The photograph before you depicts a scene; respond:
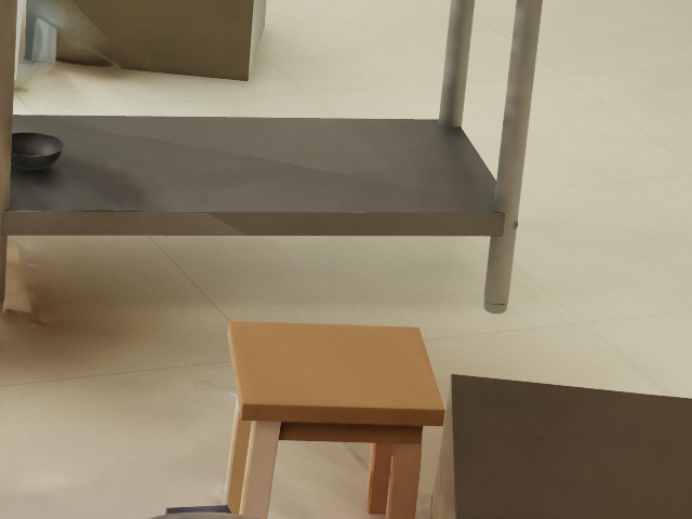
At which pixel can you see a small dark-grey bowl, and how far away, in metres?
[30,156], 4.939 metres

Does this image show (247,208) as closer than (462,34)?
Yes

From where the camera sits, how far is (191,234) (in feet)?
16.025

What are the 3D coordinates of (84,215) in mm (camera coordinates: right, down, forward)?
(-433, -73, 4834)

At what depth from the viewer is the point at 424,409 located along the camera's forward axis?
156.73 inches

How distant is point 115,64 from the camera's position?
6.093 meters

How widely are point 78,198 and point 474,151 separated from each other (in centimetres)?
77.8

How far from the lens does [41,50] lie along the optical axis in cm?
609.1

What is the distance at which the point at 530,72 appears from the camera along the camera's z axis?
4892 mm

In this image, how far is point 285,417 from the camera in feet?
13.000

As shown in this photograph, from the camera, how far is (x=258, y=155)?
5144mm

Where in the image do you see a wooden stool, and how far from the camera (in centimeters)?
[314,386], 401.6 centimeters

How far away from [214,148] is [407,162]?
342 millimetres

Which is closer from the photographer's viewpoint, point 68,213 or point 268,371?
point 268,371

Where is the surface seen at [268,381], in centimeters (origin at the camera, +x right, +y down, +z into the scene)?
(-10.7, 16.8, 402.0)

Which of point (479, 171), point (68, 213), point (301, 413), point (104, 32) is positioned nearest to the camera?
point (301, 413)

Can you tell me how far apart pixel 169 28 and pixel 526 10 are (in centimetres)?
138.4

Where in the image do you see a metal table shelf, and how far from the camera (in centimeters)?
(373, 182), 506.7 centimeters

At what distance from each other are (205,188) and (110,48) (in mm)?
1181

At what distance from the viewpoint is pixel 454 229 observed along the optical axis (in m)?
4.977
